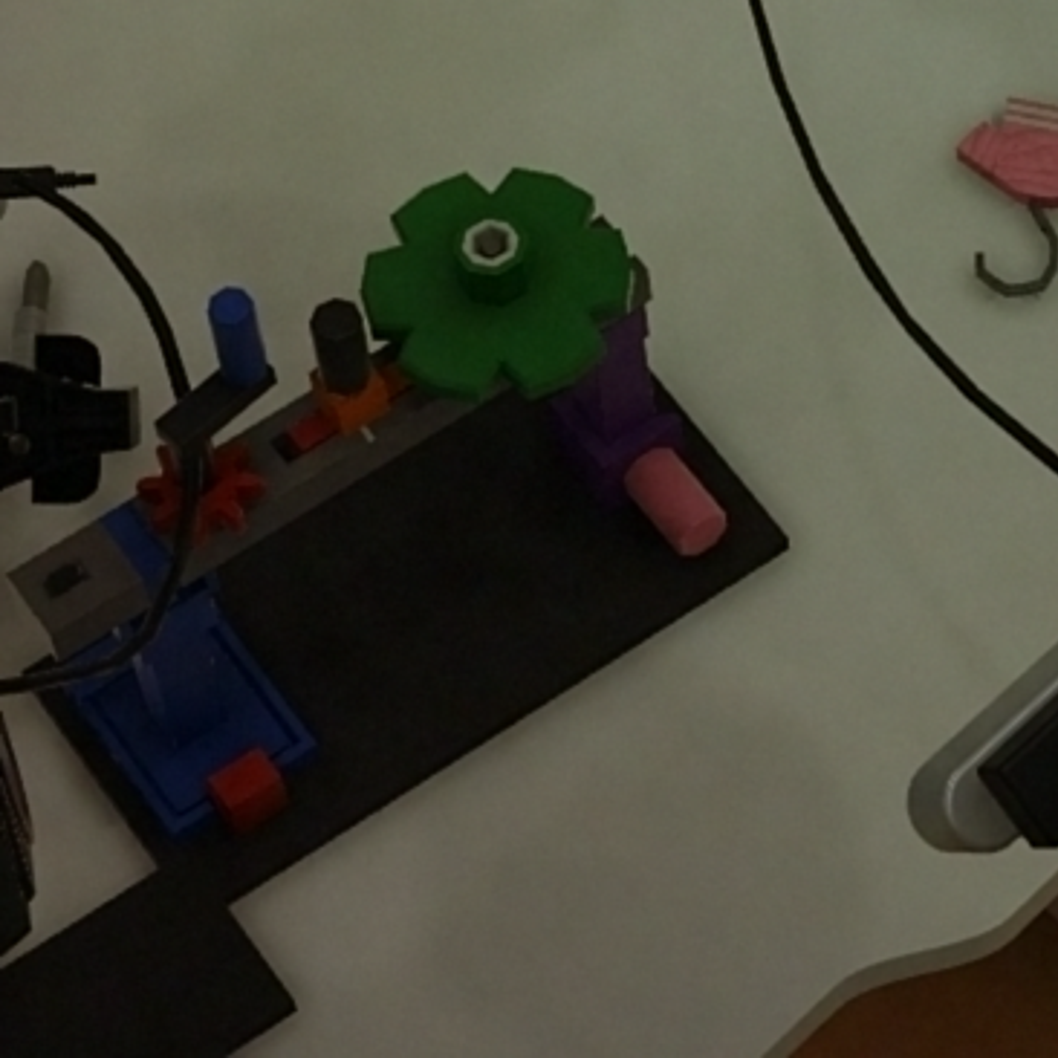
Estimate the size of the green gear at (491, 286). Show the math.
True size ≈ 8.9 cm
Opposite edges: (358, 294), (632, 278)
Apparent size = √((632 − 358)² + (294 − 278)²) = 274 px
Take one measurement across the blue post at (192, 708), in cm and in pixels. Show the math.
True size ≈ 4.4 cm
Opposite edges: (130, 750), (241, 676)
Apparent size = √((241 − 130)² + (750 − 676)²) = 133 px
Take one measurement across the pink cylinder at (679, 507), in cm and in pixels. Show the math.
True size ≈ 3.9 cm
Opposite edges: (638, 456), (710, 544)
Apparent size = √((710 − 638)² + (544 − 456)²) = 114 px
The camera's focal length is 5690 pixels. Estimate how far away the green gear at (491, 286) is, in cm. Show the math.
Distance = focal length × true size ÷ apparent size = 5690 × 8.9 ÷ 274 = 184.8 cm
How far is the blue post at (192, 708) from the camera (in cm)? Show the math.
Distance = focal length × true size ÷ apparent size = 5690 × 4.4 ÷ 133 = 188.2 cm
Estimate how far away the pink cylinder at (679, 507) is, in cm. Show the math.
Distance = focal length × true size ÷ apparent size = 5690 × 3.9 ÷ 114 = 194.7 cm
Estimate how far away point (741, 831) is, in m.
1.901
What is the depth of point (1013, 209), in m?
2.046
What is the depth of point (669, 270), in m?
2.032
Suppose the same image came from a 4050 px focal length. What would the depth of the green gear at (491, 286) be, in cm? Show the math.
Distance = focal length × true size ÷ apparent size = 4050 × 8.9 ÷ 274 = 131.6 cm
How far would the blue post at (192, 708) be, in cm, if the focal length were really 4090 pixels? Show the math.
Distance = focal length × true size ÷ apparent size = 4090 × 4.4 ÷ 133 = 135.3 cm
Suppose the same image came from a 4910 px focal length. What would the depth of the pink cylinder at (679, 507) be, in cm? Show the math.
Distance = focal length × true size ÷ apparent size = 4910 × 3.9 ÷ 114 = 168.0 cm
